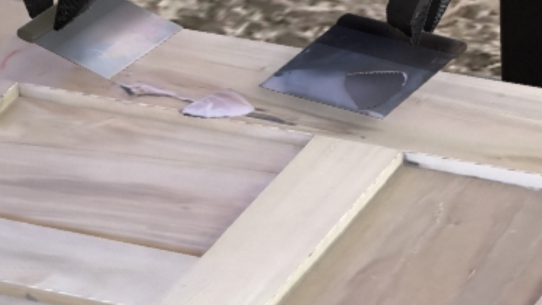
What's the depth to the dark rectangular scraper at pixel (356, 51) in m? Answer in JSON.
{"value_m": 3.30}
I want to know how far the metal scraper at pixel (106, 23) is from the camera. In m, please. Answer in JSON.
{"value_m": 3.33}
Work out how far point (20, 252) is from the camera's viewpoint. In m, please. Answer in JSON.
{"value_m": 3.06}
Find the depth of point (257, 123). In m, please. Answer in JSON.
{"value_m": 3.23}
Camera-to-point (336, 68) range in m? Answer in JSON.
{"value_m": 3.28}
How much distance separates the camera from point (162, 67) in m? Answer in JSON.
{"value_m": 3.33}
